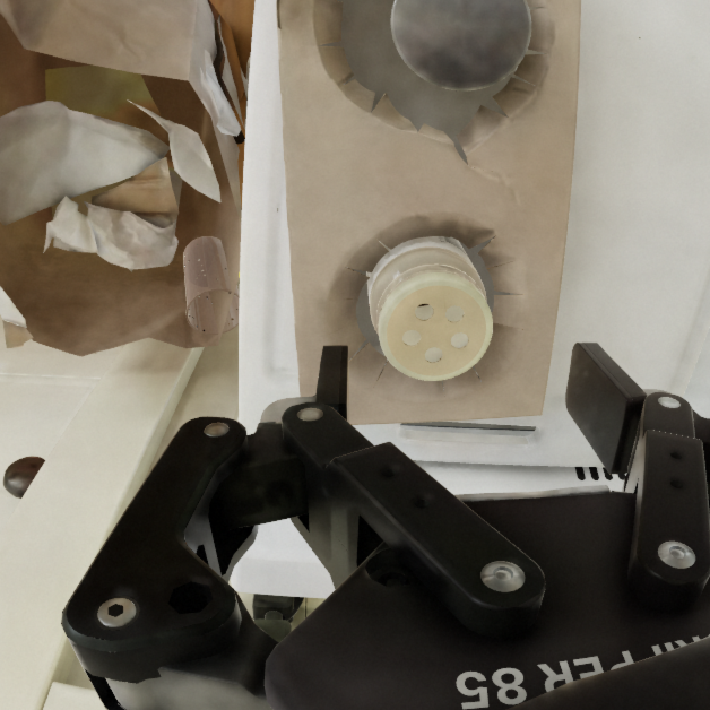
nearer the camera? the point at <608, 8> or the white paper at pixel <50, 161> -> The point at <608, 8>, by the look of it.
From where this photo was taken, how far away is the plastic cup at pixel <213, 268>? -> Somewhere near 487 millimetres.
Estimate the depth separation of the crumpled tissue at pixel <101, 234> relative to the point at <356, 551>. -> 385 millimetres, approximately.
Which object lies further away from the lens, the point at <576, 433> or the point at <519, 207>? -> I think the point at <576, 433>.
